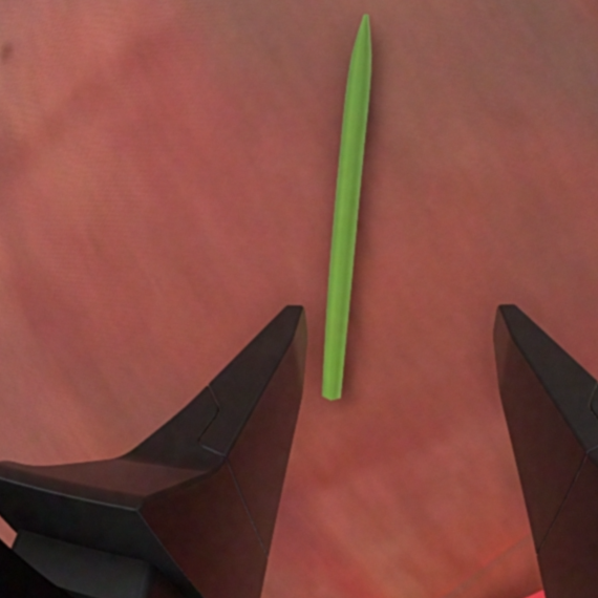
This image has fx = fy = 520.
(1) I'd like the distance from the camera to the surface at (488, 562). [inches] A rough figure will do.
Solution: About 6 inches.
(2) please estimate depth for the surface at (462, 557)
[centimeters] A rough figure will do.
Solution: About 15 centimeters.
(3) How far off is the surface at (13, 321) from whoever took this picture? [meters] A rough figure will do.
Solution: About 0.17 meters.
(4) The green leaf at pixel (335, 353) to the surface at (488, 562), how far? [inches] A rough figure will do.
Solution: About 4 inches.
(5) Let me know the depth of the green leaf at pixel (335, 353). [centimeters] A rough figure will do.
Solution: About 15 centimeters.
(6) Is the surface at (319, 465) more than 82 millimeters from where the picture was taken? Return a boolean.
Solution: True
